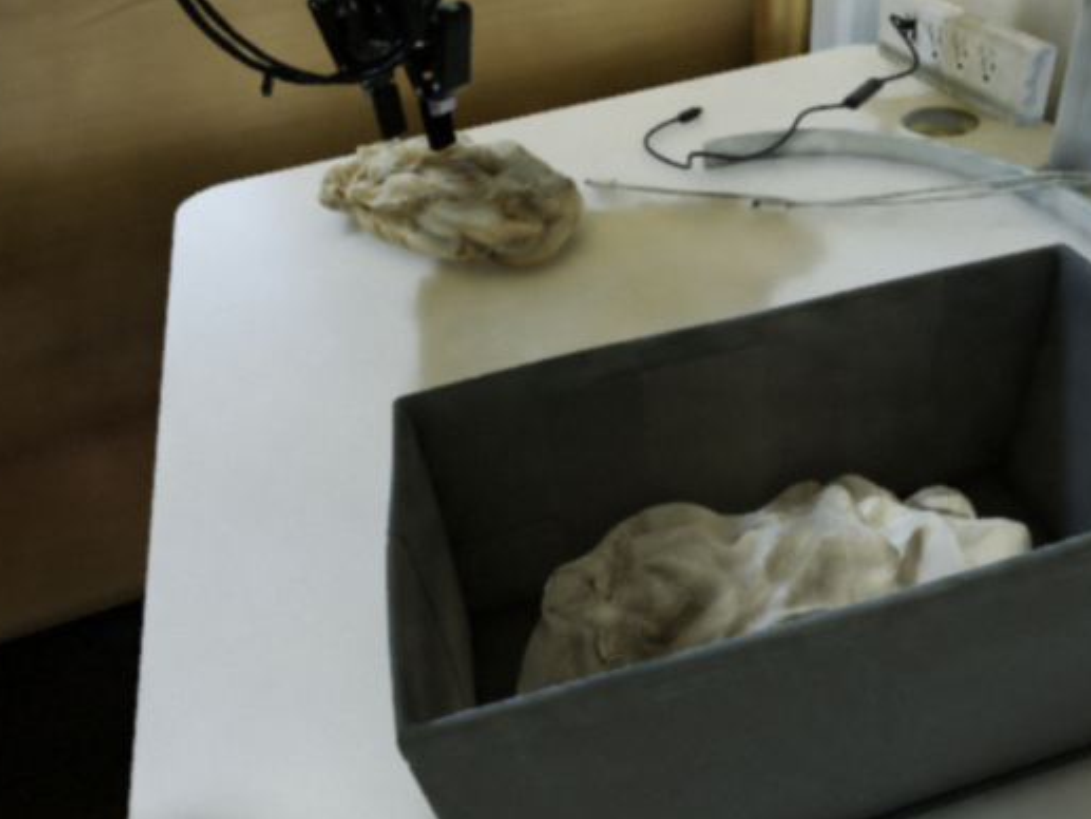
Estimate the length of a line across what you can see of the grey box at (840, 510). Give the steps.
Actual size ≈ 19.6 cm
Endpoints: (776, 308), (935, 810)
Size in the image = √((935 − 776)² + (810 − 308)²) = 527 px
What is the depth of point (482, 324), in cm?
60.1
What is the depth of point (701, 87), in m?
0.906
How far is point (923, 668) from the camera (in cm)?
26.4
